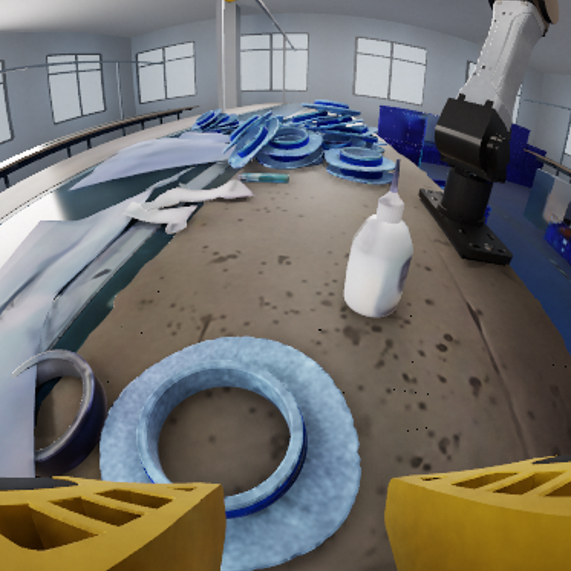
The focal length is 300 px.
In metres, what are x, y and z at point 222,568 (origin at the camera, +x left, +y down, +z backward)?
(0.024, 0.110, -0.075)

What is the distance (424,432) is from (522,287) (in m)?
0.224

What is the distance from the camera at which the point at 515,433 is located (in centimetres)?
12.3

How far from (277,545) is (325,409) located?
73 millimetres

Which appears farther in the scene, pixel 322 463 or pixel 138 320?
pixel 138 320

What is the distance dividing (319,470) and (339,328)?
0.101 meters

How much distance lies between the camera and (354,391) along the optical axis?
0.515ft

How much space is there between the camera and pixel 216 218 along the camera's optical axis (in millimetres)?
342

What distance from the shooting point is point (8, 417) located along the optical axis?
0.326ft

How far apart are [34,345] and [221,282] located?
156 mm

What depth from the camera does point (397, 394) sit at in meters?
0.154

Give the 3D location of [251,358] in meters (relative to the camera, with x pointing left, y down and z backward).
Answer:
(0.020, 0.043, -0.168)

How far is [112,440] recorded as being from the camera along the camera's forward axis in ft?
0.390

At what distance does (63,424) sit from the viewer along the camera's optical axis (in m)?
0.124

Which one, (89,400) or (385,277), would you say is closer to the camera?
(89,400)

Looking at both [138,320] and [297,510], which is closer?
[297,510]

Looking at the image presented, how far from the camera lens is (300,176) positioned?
49.0 cm

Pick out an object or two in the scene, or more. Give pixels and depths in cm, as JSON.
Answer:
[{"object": "white glue bottle", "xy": [378, 259], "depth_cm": 17.7}, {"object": "dark tape roll", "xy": [55, 455], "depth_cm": 9.4}, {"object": "light blue flanged ring", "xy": [314, 499], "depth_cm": 10.4}, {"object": "white crumpled strip", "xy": [152, 215], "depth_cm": 33.5}]
